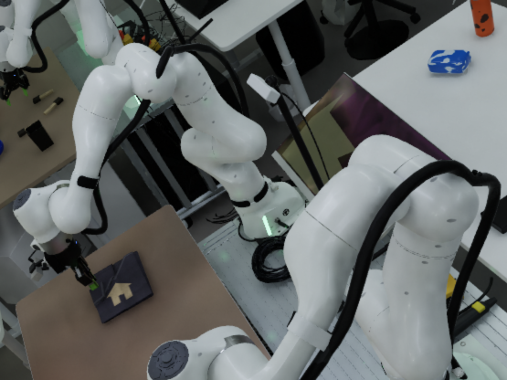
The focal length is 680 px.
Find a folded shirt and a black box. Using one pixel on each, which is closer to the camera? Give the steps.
Folded shirt: at (110, 301), depth ≈ 198.7 cm
Black box: at (35, 131), depth ≈ 296.5 cm
Depths: 198.7 < 296.5
Answer: folded shirt
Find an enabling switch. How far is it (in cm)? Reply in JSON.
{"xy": [466, 316], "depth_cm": 159.5}
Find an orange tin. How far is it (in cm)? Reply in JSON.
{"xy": [481, 8], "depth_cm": 211.4}
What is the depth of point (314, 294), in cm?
97.3
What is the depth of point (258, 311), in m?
1.93
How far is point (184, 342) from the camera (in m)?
1.03
